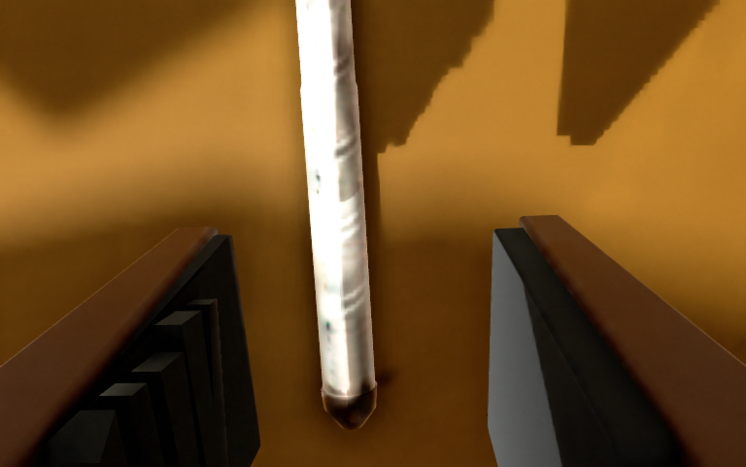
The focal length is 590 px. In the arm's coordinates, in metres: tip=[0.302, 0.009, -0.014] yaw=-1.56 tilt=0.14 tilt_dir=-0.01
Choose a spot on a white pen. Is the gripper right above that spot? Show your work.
White pen: pixel (326, 203)
Where the gripper would land: (376, 252)
Gap right in the picture ≈ -0.008 m
Gap up in the picture ≈ 0.011 m
Picture right, in the arm's axes = (cos(yaw), sin(yaw)) = (cos(-1.56), sin(-1.56)) = (0.011, -1.000)
Picture up, in the arm's axes = (-sin(yaw), cos(yaw)) = (1.000, 0.011)
Move = gap right * picture right + gap up * picture up = -0.008 * (0.011, -1.000) + 0.011 * (1.000, 0.011) = (0.011, 0.008) m
Goal = tip + move = (0.302, 0.009) + (0.011, 0.008) = (0.313, 0.017) m
Distance to move = sqrt(0.011^2 + 0.008^2) = 0.014 m
Lined up (within 0.02 m)? 0.014 < 0.02, so yes
